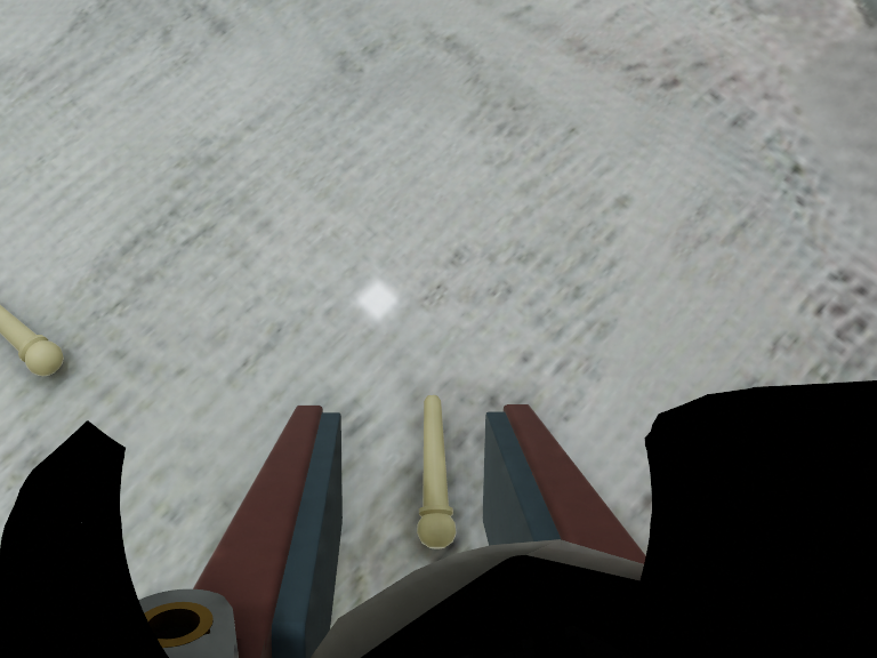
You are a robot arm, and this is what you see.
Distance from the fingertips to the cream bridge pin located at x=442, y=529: 2.3 cm.
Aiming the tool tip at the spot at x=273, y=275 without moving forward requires 2.9 cm to the left and 2.3 cm up.
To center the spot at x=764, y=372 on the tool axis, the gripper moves 7.4 cm to the right and 0.5 cm up.
